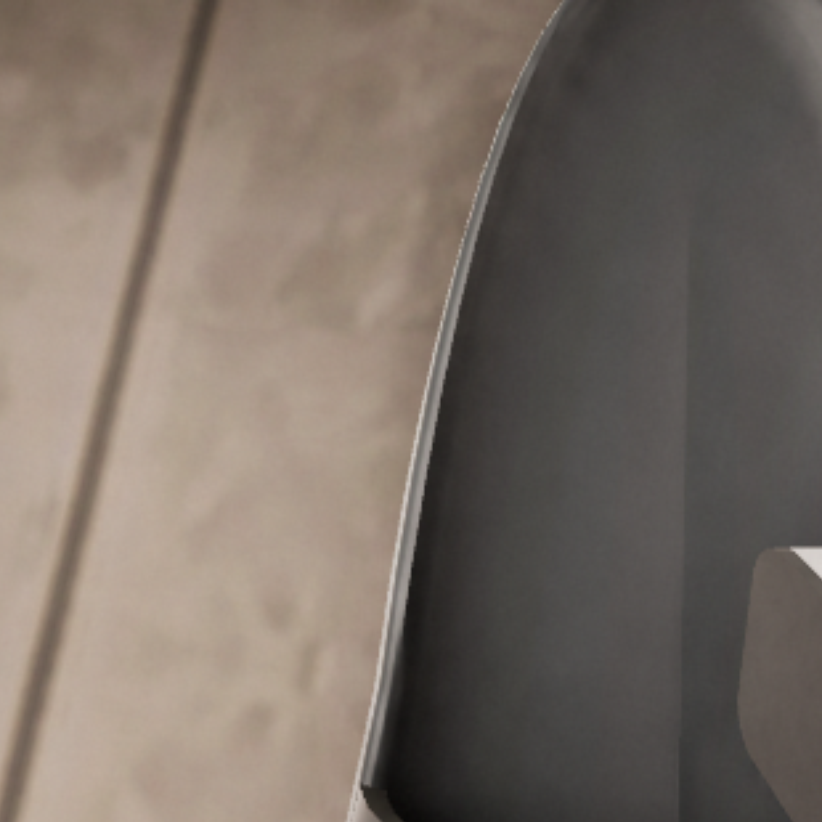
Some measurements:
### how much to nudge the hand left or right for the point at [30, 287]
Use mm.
left: 51 millimeters

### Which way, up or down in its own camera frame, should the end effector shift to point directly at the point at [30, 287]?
up

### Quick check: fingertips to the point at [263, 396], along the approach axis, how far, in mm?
83 millimeters

